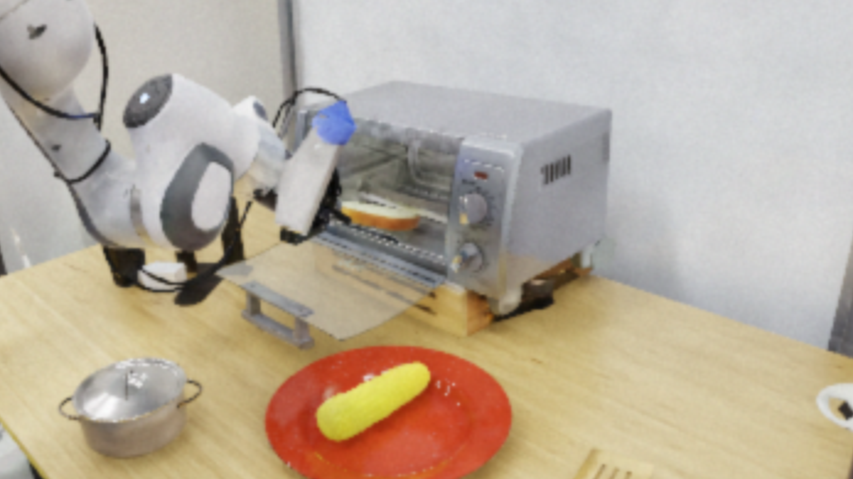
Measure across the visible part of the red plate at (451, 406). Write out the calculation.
True size ≈ 25.2 cm
Opposite edges: (265, 420), (510, 420)
Size in pixels = 510 − 265 = 245 px
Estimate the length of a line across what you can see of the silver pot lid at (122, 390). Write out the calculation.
True size ≈ 12.1 cm
Opposite edges: (74, 403), (186, 375)
Size in pixels = √((186 − 74)² + (403 − 375)²) = 115 px
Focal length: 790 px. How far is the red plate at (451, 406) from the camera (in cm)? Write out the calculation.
Distance from the camera = focal length × true size / size in pixels = 790 × 25.2 / 245 = 81.3 cm
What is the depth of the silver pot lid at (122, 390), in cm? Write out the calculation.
Distance from the camera = focal length × true size / size in pixels = 790 × 12.1 / 115 = 83.1 cm
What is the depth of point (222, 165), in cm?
81.7
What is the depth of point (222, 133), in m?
0.827
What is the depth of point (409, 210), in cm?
116.4
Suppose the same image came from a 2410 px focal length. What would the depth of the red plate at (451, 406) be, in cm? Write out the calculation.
Distance from the camera = focal length × true size / size in pixels = 2410 × 25.2 / 245 = 247.9 cm
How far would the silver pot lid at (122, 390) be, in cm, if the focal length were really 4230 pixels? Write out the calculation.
Distance from the camera = focal length × true size / size in pixels = 4230 × 12.1 / 115 = 445.1 cm
